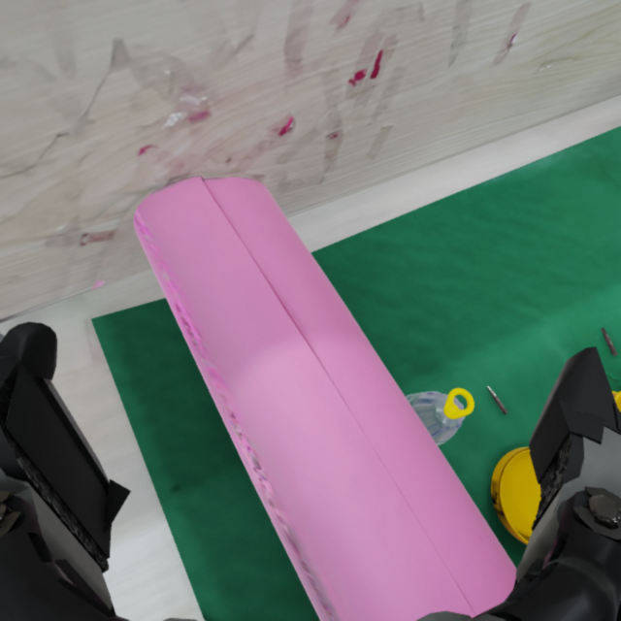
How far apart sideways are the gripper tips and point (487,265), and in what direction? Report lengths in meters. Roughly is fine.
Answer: I need to move sideways to line up with point (487,265), and the move is 0.18 metres right.
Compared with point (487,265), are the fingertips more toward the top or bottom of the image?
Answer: The fingertips are closer to the bottom edge than point (487,265).
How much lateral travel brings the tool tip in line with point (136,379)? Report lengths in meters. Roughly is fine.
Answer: The off-center distance of point (136,379) from the gripper centerline is 0.15 metres left.
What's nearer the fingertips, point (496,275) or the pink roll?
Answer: Of point (496,275) and the pink roll, the fingers are closer to the pink roll.
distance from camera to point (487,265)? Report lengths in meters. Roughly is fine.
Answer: By my estimate, point (487,265) is 0.45 metres from the camera.
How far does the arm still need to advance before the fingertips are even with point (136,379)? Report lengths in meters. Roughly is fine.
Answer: Ignoring sideways offset, point (136,379) is ahead of the fingertips along the gripper's pointing direction by 0.16 metres.
